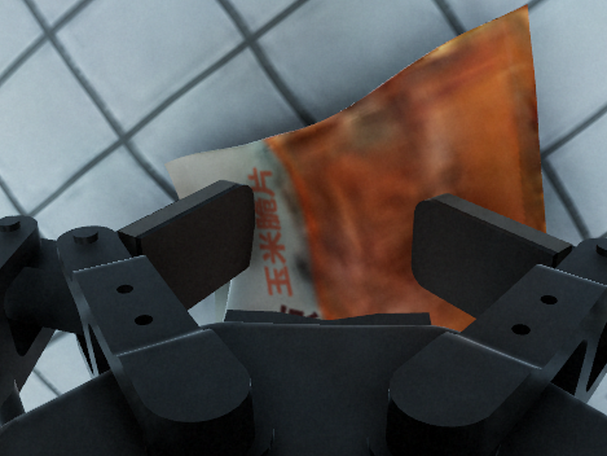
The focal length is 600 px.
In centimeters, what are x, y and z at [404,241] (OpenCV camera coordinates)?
(2.3, 0.3, 13.8)

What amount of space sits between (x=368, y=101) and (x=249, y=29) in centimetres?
4.2

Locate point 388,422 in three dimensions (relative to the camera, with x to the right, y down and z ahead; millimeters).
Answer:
(9, 21, 62)

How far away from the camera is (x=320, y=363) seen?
79 millimetres

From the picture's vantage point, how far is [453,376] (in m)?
0.063

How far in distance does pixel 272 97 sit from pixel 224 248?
0.151 feet

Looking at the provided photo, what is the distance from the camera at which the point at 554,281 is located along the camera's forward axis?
0.083 metres

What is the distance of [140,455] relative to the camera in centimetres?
6.3

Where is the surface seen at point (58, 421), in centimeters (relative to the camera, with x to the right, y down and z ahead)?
(-2.9, 2.4, 6.7)

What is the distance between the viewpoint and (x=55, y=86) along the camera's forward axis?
0.161 metres

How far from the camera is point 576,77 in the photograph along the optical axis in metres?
0.152

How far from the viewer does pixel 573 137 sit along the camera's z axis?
0.159m

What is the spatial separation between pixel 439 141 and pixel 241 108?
5.7 centimetres

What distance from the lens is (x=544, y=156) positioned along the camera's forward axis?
0.532ft

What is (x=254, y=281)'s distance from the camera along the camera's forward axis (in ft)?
0.479
